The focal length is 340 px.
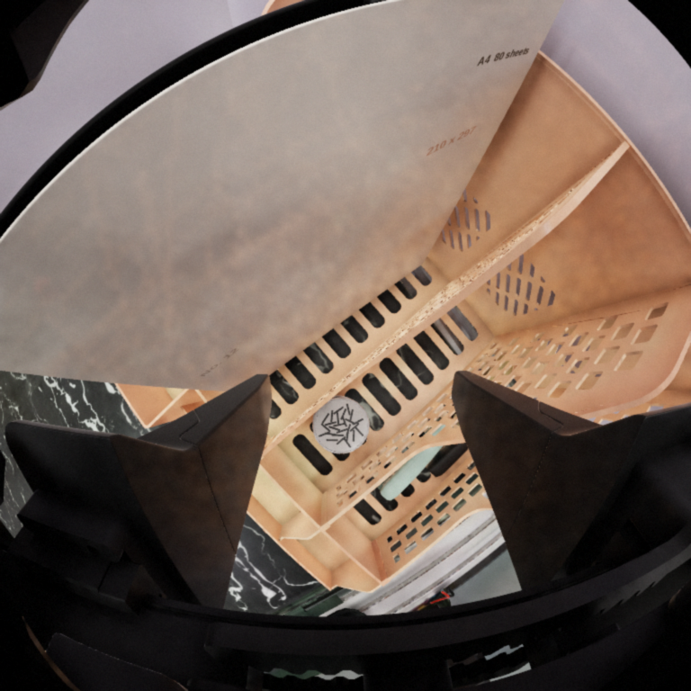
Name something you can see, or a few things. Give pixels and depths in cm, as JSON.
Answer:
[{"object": "orange storage organizer", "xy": [603, 186], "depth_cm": 13.1}]

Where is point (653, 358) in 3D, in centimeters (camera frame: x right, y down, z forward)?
(13.9, 0.6, 10.9)

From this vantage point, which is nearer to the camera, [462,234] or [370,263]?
[370,263]

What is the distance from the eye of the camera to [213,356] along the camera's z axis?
19.1 centimetres

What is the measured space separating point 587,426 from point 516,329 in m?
0.28

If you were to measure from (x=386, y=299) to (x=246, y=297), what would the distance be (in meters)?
0.23

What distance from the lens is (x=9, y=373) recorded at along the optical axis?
0.33 meters

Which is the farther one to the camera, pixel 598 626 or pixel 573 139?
pixel 573 139

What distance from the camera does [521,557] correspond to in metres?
0.07

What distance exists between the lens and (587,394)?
0.454ft

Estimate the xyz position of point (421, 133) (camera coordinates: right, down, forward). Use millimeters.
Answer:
(31, -86, 118)

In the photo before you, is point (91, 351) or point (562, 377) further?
point (562, 377)

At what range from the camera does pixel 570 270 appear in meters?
0.20

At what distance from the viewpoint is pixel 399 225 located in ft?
0.67

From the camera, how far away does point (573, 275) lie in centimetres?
19.8

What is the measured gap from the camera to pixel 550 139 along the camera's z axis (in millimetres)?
139

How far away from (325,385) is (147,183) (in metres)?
0.30

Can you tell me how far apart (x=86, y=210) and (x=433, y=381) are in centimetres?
34.4
